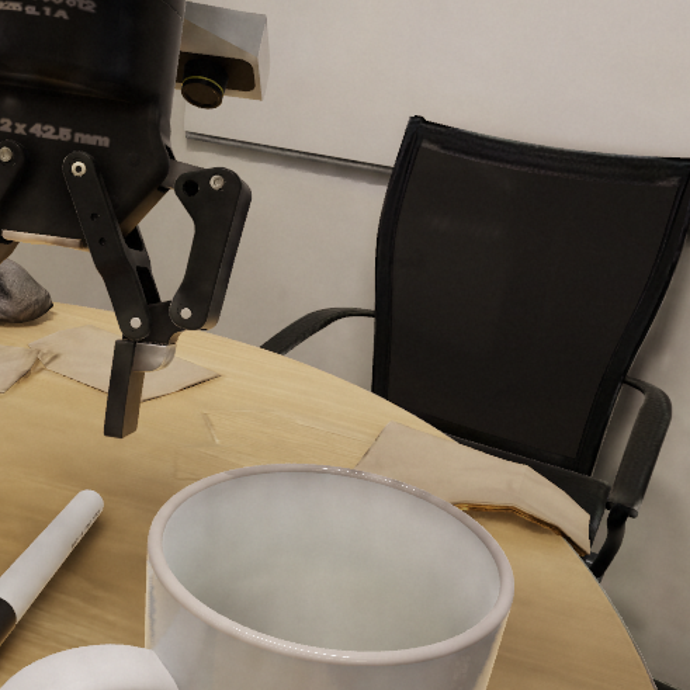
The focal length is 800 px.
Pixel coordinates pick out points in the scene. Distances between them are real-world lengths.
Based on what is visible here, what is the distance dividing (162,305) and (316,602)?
12.2 centimetres

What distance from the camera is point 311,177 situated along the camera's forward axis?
1561 mm

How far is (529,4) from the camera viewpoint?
1.268m

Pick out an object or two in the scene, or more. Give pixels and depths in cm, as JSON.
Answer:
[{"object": "white pen", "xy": [54, 544], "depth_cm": 36.6}, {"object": "chair", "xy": [506, 304], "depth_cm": 125.9}, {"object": "white mug", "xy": [368, 589], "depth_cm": 24.3}]

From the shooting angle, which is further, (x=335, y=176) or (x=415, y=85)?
(x=335, y=176)

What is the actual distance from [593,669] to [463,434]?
3.198 feet

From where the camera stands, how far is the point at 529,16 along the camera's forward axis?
4.170 ft

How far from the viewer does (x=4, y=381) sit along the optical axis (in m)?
0.584

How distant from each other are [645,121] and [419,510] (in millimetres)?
1123

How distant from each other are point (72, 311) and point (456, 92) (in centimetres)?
81.6

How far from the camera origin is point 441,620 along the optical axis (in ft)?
0.739

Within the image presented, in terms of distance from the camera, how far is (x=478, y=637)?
168 mm

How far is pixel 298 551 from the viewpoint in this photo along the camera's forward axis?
0.242 m

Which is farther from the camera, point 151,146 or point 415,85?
point 415,85

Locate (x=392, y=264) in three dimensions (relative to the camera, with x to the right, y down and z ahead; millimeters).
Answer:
(76, -127, 1304)

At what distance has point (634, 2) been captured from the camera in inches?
46.84

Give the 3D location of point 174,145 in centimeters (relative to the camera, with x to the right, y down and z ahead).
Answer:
(-36.3, -42.2, 173.2)
